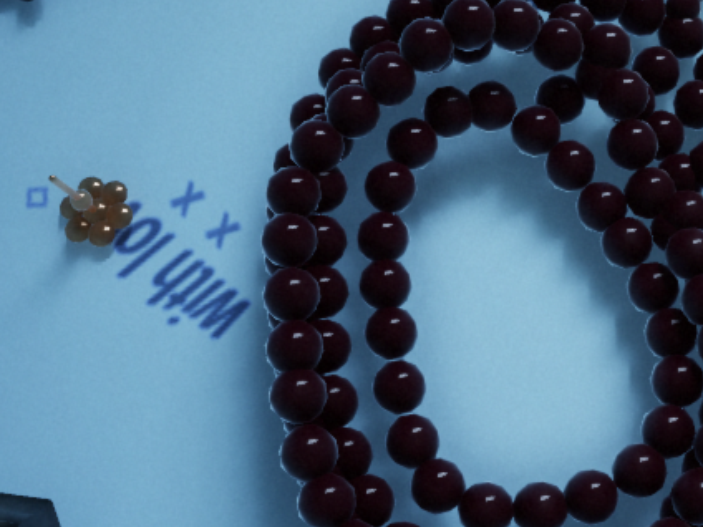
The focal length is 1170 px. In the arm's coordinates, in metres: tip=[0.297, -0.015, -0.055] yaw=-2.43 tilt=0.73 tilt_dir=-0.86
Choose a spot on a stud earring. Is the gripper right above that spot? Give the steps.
Stud earring: pixel (87, 211)
Going straight down, the gripper lands at: (543, 522)
Offset right in the image: about -0.051 m
Offset up in the image: about 0.035 m
Image right, in the arm's axes = (cos(yaw), sin(yaw)) = (cos(-2.43), sin(-2.43)) = (-0.757, -0.653)
Image up, in the arm's axes = (-sin(yaw), cos(yaw)) = (0.653, -0.757)
Move = offset right * image right + offset up * image up = -0.051 * (-0.757, -0.653) + 0.035 * (0.653, -0.757) = (0.061, 0.007) m
New position = tip + move = (0.297, -0.015) + (0.061, 0.007) = (0.358, -0.008) m
Length of the move = sqrt(0.061^2 + 0.007^2) = 0.061 m
Lined up (within 0.02 m)? 0.061 >= 0.02, so no
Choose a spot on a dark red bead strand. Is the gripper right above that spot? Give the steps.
Dark red bead strand: pixel (344, 75)
Going straight down, the gripper lands at: (543, 522)
Offset right in the image: about -0.021 m
Offset up in the image: about 0.047 m
Image right, in the arm's axes = (cos(yaw), sin(yaw)) = (cos(-2.43), sin(-2.43)) = (-0.757, -0.653)
Image up, in the arm's axes = (-sin(yaw), cos(yaw)) = (0.653, -0.757)
Move = offset right * image right + offset up * image up = -0.021 * (-0.757, -0.653) + 0.047 * (0.653, -0.757) = (0.047, -0.022) m
New position = tip + move = (0.297, -0.015) + (0.047, -0.022) = (0.344, -0.037) m
Length of the move = sqrt(0.047^2 + (-0.022)^2) = 0.052 m
Lined up (within 0.02 m)? 0.052 >= 0.02, so no
